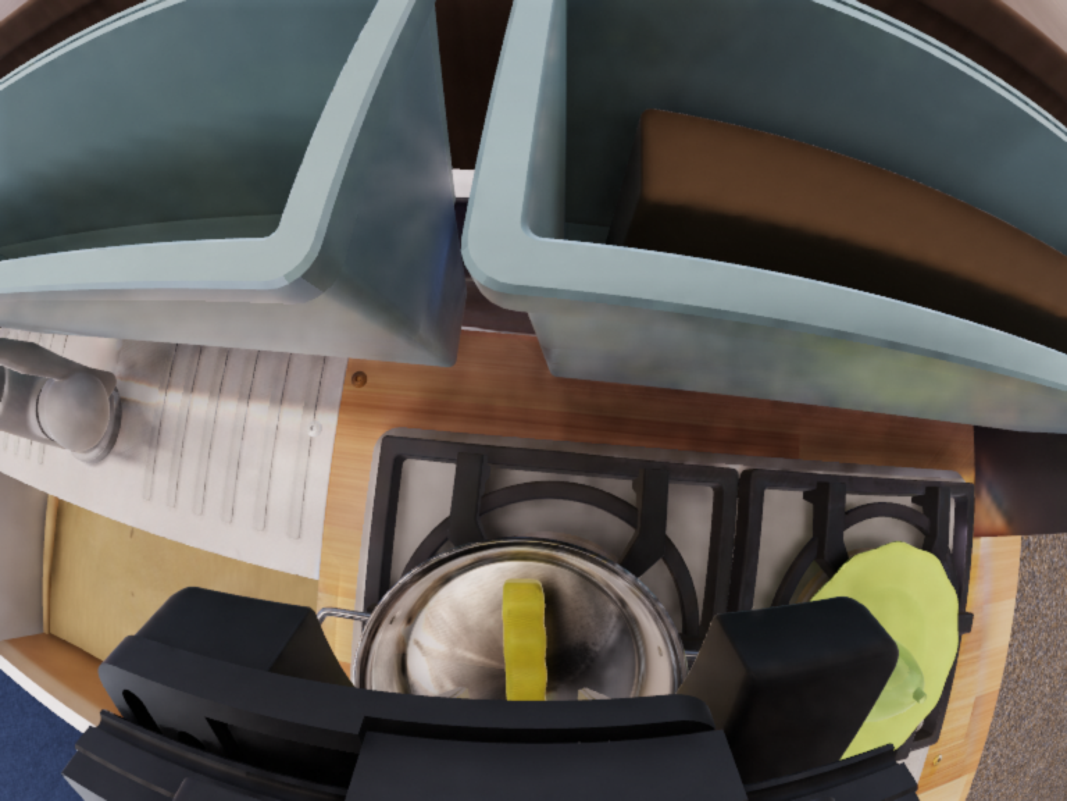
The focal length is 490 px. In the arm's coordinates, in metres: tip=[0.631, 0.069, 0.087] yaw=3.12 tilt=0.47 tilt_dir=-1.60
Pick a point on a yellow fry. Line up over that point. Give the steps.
Yellow fry: at (520, 632)
Spot straight below the gripper: (523, 686)
Error right in the image ≈ -0.001 m
Error up in the image ≈ 0.024 m
Image right, in the arm's axes = (cos(yaw), sin(yaw)) = (cos(3.12), sin(3.12)) = (-1.000, 0.022)
Image up, in the arm's axes = (-sin(yaw), cos(yaw)) = (-0.022, -1.000)
Move = error right * image right + error up * image up = -0.001 * (-1.000, 0.022) + 0.024 * (-0.022, -1.000) = (0.000, -0.024) m
Goal = tip + move = (0.631, 0.069) + (0.000, -0.024) = (0.631, 0.045) m
Length of the move = sqrt(0.000^2 + (-0.024)^2) = 0.024 m
Already lined up (within 0.02 m)? 0.024 >= 0.02, so no
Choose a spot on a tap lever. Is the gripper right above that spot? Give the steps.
Tap lever: at (75, 395)
Spot straight below the gripper: (523, 686)
Error right in the image ≈ -0.191 m
Error up in the image ≈ 0.096 m
Image right, in the arm's axes = (cos(yaw), sin(yaw)) = (cos(3.12), sin(3.12)) = (-1.000, 0.022)
Image up, in the arm's axes = (-sin(yaw), cos(yaw)) = (-0.022, -1.000)
Move = error right * image right + error up * image up = -0.191 * (-1.000, 0.022) + 0.096 * (-0.022, -1.000) = (0.189, -0.100) m
Goal = tip + move = (0.631, 0.069) + (0.189, -0.100) = (0.820, -0.031) m
Length of the move = sqrt(0.189^2 + (-0.100)^2) = 0.214 m
Lined up (within 0.02 m)? 0.214 >= 0.02, so no
